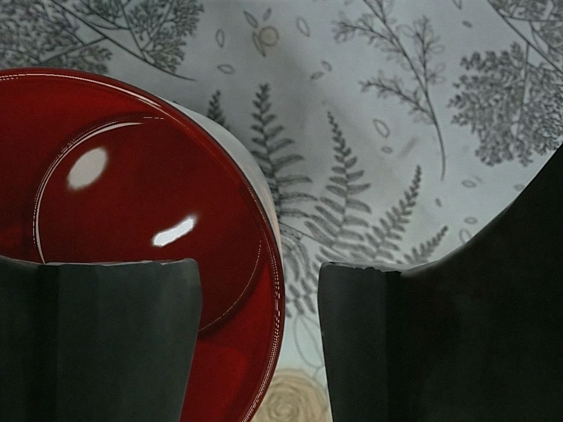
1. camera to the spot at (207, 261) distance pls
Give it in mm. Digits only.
227
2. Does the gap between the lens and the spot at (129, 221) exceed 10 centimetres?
Yep.
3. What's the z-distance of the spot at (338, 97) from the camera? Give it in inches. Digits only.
9.1
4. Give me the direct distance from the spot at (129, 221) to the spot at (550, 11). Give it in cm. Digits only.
18.9
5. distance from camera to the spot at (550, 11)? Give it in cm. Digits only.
23.0
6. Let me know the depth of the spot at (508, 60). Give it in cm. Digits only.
23.2
